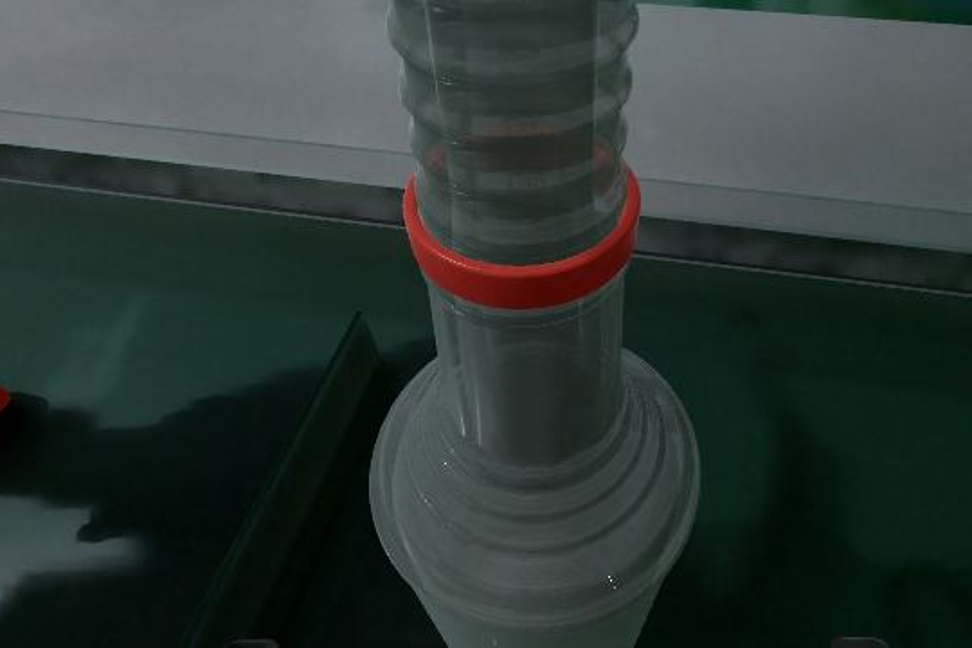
From the wrist camera, does the spot at pixel column 245, row 548 show up left or right of the gripper?
left
Should the end effector go left or right so it's aligned with the spot at pixel column 278, row 186?
left
Quick one: is the spot at pixel column 366, row 375 leftward of the tool tip? Write 1 for yes and 0 for no.
1
What is the forward (approach-axis) distance from the jaw tips to the spot at pixel column 245, row 548 in centimetres? Roughly is fine. Number only.
8
How far back from the lens is the spot at pixel column 278, row 186 in centimetres? Roughly is fine. Number only.
37
how far is the spot at pixel column 366, row 375 in front of gripper along the direction its pointing
Report lengths in centimetres. Roughly is fine. Number only.
17
